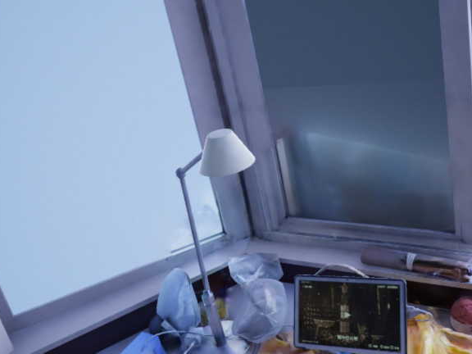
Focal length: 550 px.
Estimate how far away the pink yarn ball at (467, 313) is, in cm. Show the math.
Real size ≈ 6.5 cm
Endpoints: (467, 296), (467, 324)
Size in pixels = 324 - 296 = 28 px
Distance = focal length · real size / size in pixels = 550 · 6.5 / 28 = 127.7 cm
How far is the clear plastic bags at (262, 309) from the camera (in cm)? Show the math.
Real size ≈ 17.5 cm
Endpoints: (251, 341), (274, 279)
Size in pixels = √((274 - 251)² + (341 - 279)²) = 66 px
Distance = focal length · real size / size in pixels = 550 · 17.5 / 66 = 145.8 cm
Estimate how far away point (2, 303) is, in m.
1.516
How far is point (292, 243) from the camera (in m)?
1.644
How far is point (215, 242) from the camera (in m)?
1.700
